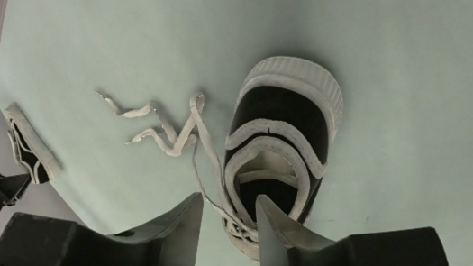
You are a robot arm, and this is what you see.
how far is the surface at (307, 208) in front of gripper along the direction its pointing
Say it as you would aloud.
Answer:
Nine millimetres.
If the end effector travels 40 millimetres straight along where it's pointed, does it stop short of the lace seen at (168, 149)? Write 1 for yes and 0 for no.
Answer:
1
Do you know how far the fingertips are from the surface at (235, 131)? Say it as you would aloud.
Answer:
Thirty-six millimetres.
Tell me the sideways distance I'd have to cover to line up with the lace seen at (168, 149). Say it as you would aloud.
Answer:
Left: sixty-eight millimetres.
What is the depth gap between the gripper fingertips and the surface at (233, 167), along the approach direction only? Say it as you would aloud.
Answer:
Nineteen millimetres.
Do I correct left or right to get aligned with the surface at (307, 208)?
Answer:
Right.
